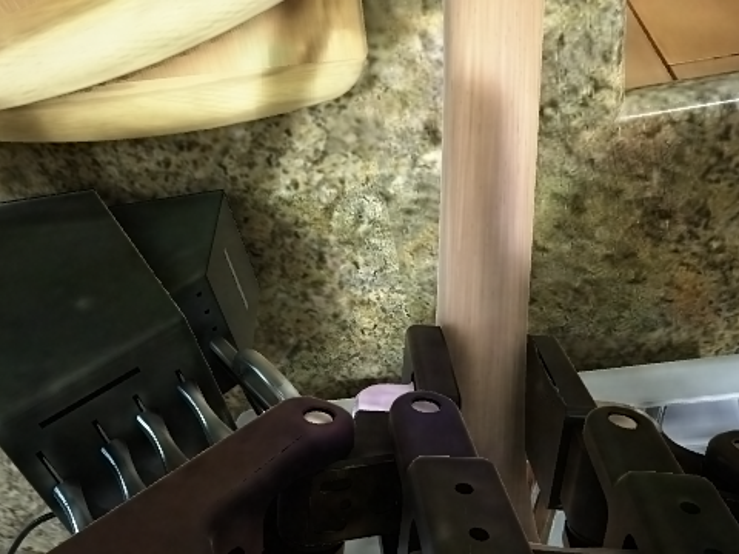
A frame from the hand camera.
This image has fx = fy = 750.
Compute the norm of the vector from point (518, 320) to the knife at (74, 513). (Unit: inches) No need to be exact. Just the number.
12

Work out how far the knife at (74, 513) is from the camera's viewpoint. (Unit: inches) No need to be exact. Just the number.
15

Tell me the distance from the camera to point (521, 456). (Unit: inches) No need to be exact. Just the number.
6

Give me the direct distance from point (248, 28) to point (200, 139). (Unit: inches) No need to be exact. Just the number.
4

Check: point (230, 62) nearer than 30 inches to camera?
Yes.

